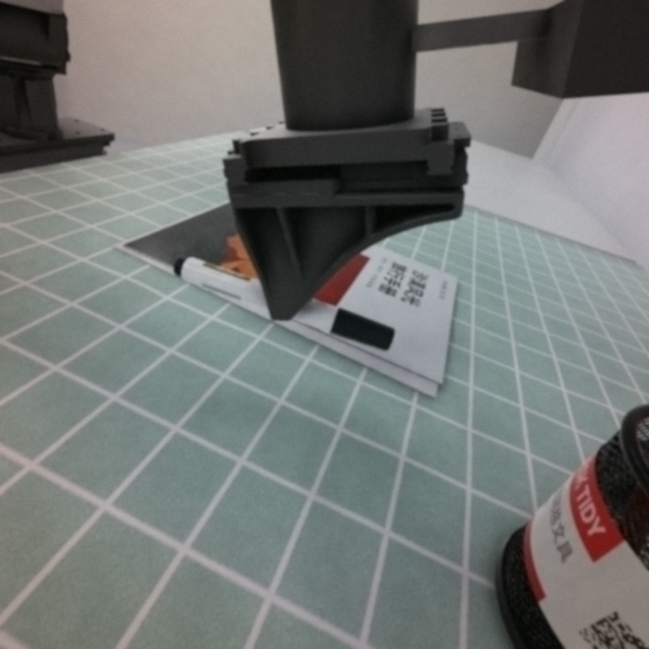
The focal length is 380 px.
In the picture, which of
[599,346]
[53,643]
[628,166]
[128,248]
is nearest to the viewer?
[53,643]

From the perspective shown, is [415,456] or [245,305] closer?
[415,456]

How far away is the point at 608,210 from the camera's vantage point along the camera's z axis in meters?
0.949

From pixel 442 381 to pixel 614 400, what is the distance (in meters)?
0.166

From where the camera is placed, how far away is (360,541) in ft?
0.578

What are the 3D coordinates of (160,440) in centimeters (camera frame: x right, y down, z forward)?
(-8.2, 5.8, 19.2)

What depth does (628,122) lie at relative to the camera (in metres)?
1.055

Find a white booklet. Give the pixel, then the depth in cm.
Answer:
(368, 359), 28.3 cm

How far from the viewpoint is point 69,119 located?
20.15 inches

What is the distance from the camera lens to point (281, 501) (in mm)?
182

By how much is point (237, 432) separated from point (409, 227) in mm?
137

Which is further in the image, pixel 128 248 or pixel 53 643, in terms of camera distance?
pixel 128 248

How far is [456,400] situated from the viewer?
27.4cm

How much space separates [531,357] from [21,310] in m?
0.393

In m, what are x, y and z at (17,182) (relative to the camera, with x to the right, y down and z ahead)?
(-0.300, -0.139, 0.376)

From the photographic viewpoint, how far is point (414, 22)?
0.141 metres

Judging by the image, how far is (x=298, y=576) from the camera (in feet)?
0.519

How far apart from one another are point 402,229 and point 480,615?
0.167 m
